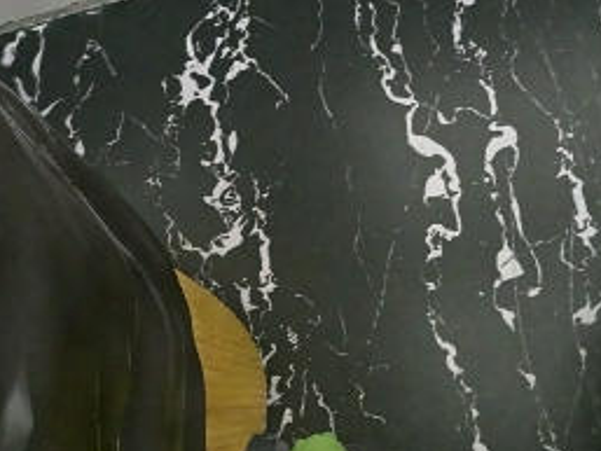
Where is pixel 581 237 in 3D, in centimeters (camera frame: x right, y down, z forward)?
(15.8, 0.6, 41.5)

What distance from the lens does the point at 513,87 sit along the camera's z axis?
1.452 ft

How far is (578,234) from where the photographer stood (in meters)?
0.416

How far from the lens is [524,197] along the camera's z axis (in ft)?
1.400

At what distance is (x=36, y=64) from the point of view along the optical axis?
1.731 feet

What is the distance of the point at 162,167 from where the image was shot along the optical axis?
1.589 feet

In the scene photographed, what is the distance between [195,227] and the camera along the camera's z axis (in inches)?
18.46

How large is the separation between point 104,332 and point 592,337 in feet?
1.007

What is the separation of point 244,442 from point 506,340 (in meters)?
0.154

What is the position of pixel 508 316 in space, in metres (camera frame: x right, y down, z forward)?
(0.116, 0.050, 0.415)

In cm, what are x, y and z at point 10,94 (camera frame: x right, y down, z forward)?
(-9.2, -4.1, 22.1)

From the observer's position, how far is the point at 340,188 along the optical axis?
45.3 centimetres

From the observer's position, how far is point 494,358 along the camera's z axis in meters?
0.412

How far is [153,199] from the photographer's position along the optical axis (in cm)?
48.0
